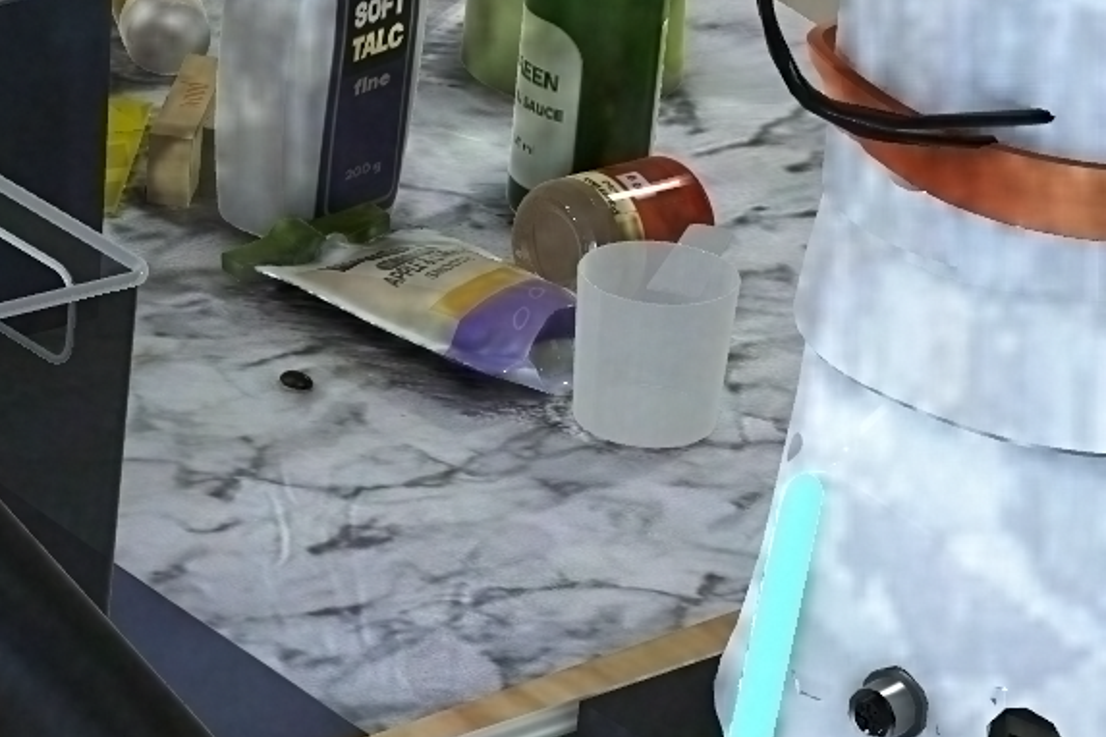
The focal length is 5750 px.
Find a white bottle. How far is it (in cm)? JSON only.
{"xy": [302, 31], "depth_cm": 185.8}
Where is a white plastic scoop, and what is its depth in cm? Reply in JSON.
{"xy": [626, 359], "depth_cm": 176.5}
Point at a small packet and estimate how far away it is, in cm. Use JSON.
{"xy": [442, 284], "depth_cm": 181.8}
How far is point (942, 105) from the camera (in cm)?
128.8
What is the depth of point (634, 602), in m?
1.68
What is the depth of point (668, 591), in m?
1.69
